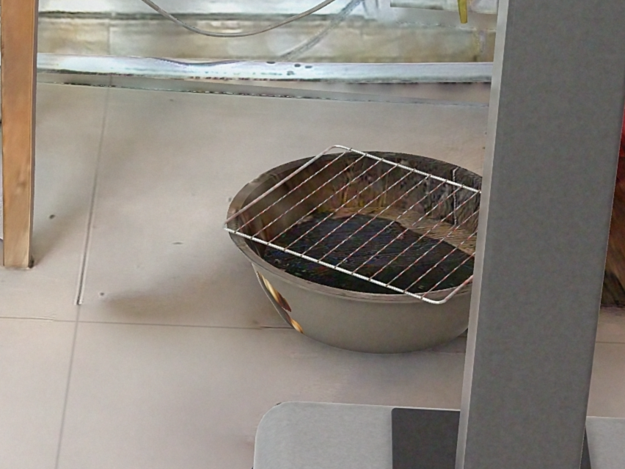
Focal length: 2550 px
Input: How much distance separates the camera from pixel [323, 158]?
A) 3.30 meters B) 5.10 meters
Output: A
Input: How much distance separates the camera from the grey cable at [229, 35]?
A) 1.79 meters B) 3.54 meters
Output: B
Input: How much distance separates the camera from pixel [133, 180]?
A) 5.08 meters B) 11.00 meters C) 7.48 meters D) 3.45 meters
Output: D
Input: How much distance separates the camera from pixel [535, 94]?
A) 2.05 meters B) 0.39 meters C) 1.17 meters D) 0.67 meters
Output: A
